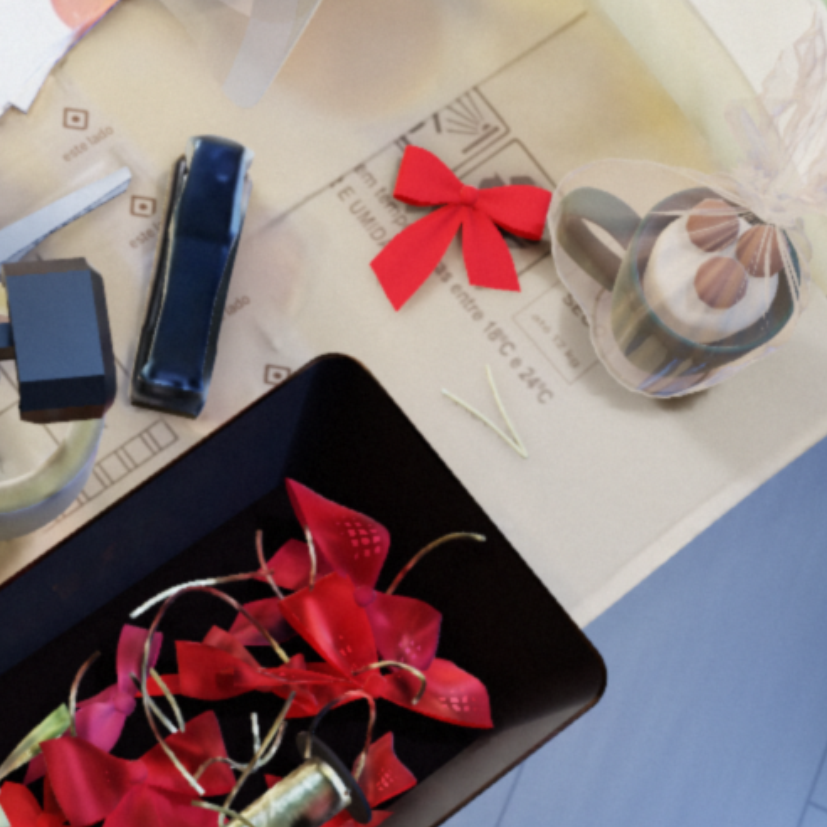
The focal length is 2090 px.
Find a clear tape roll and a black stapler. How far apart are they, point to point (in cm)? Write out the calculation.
Clear tape roll: pixel (31, 511), depth ≈ 89.2 cm
Black stapler: pixel (210, 217), depth ≈ 99.7 cm
Difference in the image plane ≈ 16.7 cm
Depth difference = 99.7 − 89.2 = 10.5 cm
Total distance = √(difference in the image plane² + depth difference²) = √(16.7² + 10.5²) = 19.7 cm
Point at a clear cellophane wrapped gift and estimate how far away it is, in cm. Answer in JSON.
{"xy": [661, 246], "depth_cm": 96.5}
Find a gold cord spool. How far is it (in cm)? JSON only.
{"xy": [283, 821], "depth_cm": 94.6}
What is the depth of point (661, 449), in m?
1.063
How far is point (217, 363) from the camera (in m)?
1.040
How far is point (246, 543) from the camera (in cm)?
101.9
